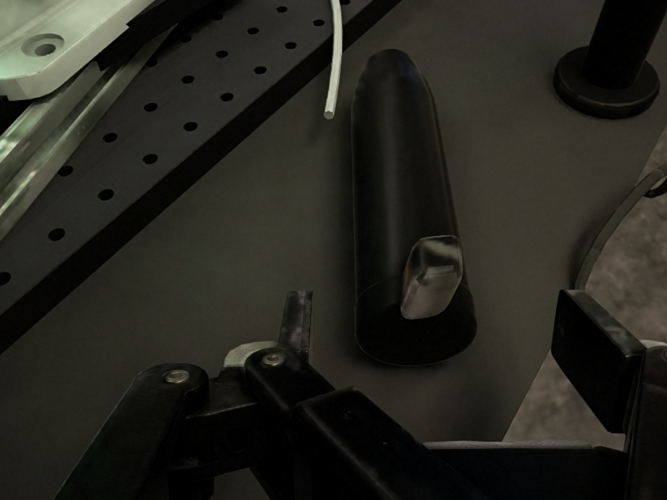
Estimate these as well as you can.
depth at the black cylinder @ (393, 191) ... 204 millimeters
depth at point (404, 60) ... 258 millimeters
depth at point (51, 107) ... 236 millimeters
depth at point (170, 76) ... 288 millimeters
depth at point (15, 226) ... 230 millimeters
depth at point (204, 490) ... 115 millimeters
